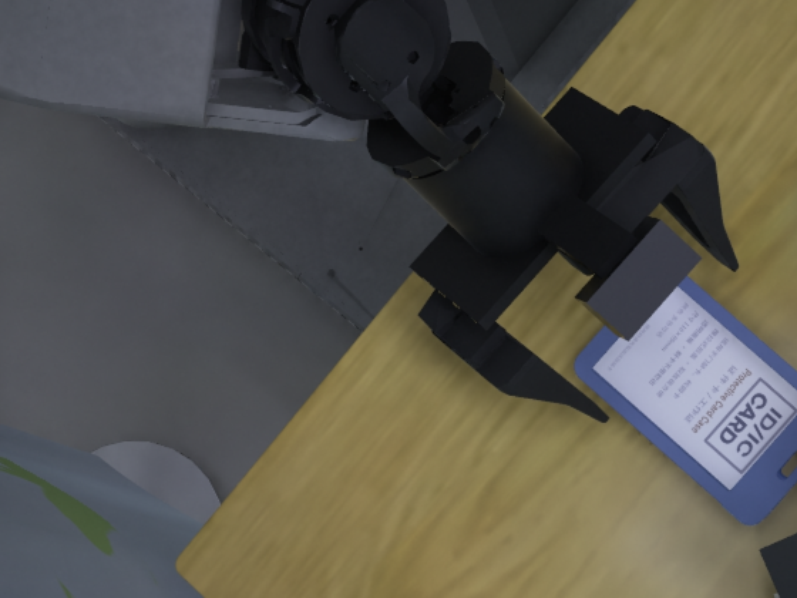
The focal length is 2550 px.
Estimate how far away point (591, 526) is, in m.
1.138
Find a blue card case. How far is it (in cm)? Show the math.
Pixel: (666, 387)
Endpoints: (659, 449), (758, 338)
Size in the image = sqrt((758 - 659)**2 + (449 - 338)**2) = 149 px
True size ~ 6.6 cm
Distance from the camera = focal length * true size / size in the image = 2550 * 6.6 / 149 = 113.0 cm
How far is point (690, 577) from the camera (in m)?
1.131
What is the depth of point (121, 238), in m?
1.940
